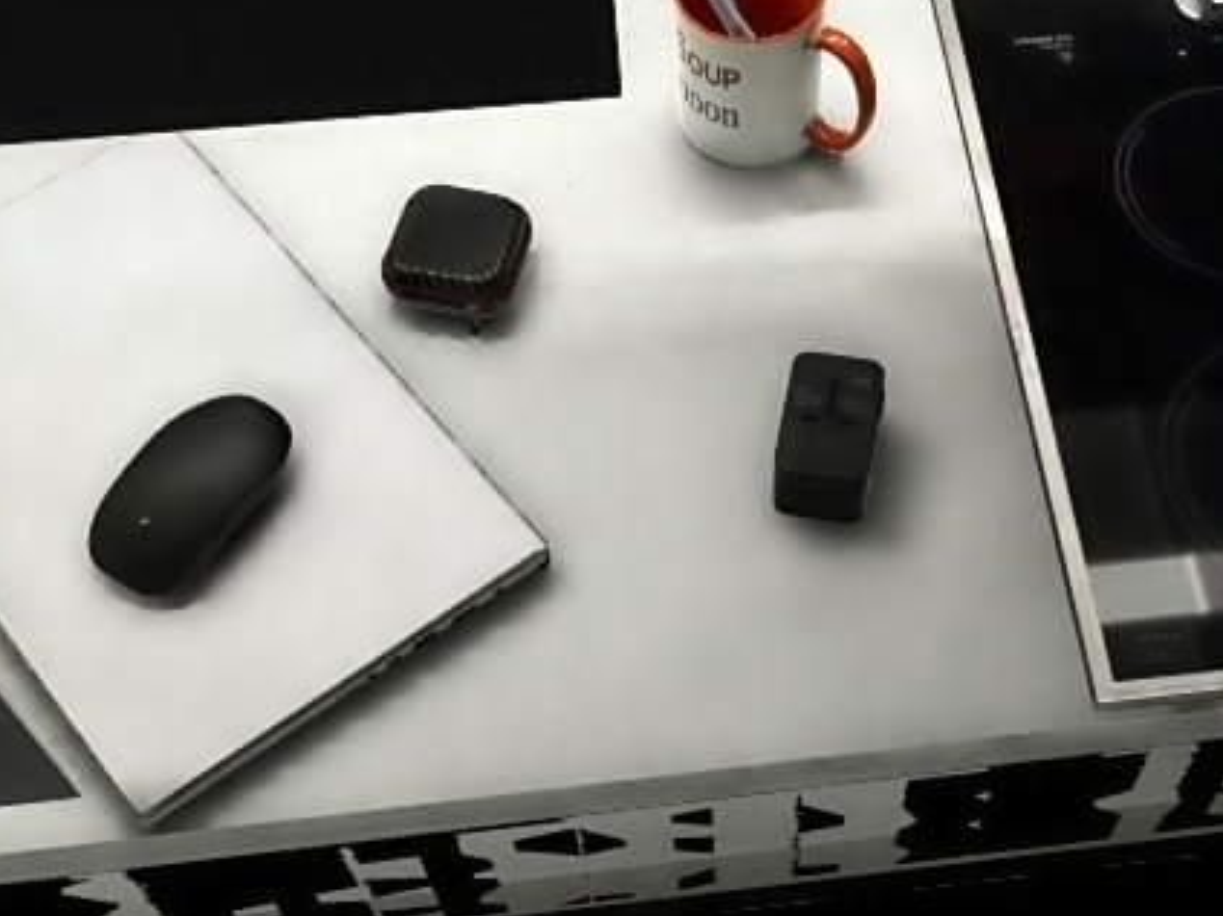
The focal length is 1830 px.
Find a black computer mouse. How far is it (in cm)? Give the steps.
Pixel: (160, 515)
Opposite edges: (112, 577), (264, 401)
Apparent size = sqrt((264 - 112)^2 + (577 - 401)^2) = 233 px
Actual size ≈ 11.4 cm
Distance from the camera = focal length * actual size / apparent size = 1830 * 11.4 / 233 = 89.5 cm
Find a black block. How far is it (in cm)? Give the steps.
Pixel: (819, 403)
Opposite edges: (813, 519), (842, 355)
Apparent size = sqrt((842 - 813)^2 + (519 - 355)^2) = 167 px
Actual size ≈ 8.6 cm
Distance from the camera = focal length * actual size / apparent size = 1830 * 8.6 / 167 = 94.2 cm
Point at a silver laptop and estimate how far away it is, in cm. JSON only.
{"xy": [39, 374], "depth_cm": 94.0}
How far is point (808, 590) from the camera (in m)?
0.915
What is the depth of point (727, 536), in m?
0.929
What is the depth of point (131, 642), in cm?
87.0
